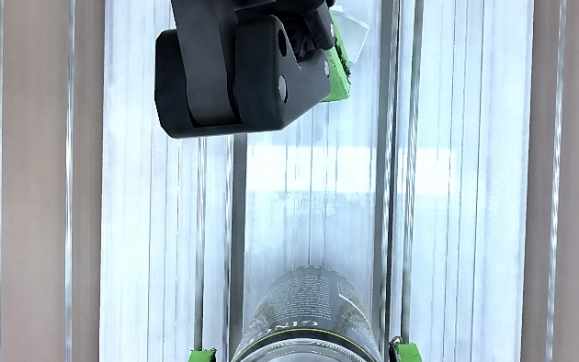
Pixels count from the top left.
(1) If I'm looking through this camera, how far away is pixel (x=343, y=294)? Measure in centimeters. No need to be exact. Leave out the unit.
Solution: 19
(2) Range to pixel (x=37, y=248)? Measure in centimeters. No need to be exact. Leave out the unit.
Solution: 27
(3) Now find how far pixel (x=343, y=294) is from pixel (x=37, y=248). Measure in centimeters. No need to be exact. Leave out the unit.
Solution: 17
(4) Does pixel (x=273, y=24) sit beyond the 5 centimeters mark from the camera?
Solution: yep
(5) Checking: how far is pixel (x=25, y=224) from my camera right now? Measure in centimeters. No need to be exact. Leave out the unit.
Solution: 27
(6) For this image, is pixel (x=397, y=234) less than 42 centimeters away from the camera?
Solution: yep
